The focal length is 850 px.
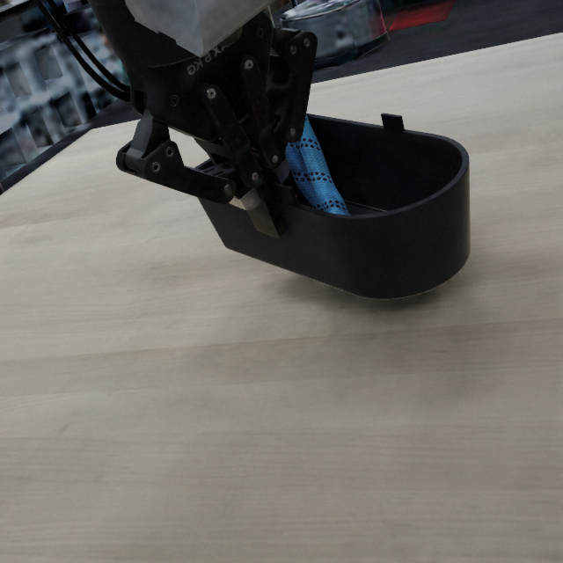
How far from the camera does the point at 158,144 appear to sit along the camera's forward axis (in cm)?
41.6

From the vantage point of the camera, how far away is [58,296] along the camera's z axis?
0.658 m

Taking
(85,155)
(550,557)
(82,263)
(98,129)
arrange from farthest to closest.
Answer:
(98,129), (85,155), (82,263), (550,557)

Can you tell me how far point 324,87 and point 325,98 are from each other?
5.4cm

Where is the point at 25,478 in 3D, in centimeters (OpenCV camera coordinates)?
(-13.4, 10.3, 44.7)

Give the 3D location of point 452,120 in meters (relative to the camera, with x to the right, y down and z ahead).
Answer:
(0.153, -0.144, 0.762)

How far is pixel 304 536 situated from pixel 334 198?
218 mm

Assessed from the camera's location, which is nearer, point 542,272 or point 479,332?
point 479,332

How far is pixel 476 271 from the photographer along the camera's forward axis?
506 millimetres

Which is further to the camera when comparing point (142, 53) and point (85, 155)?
point (85, 155)

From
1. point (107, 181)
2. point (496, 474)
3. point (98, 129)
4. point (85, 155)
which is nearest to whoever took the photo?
point (496, 474)

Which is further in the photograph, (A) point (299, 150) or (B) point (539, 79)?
(B) point (539, 79)

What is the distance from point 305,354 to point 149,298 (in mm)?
171

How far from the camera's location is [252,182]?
454 millimetres

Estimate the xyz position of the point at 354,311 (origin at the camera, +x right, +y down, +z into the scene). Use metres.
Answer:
(0.043, 0.018, 0.504)

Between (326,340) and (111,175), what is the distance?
0.512 m

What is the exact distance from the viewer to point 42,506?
421mm

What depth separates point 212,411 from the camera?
0.453m

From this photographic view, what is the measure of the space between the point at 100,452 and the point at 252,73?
0.695 ft

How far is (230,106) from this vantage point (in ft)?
1.422

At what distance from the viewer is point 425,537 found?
330mm

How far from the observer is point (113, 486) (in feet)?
1.372

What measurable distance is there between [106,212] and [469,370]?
48.5cm
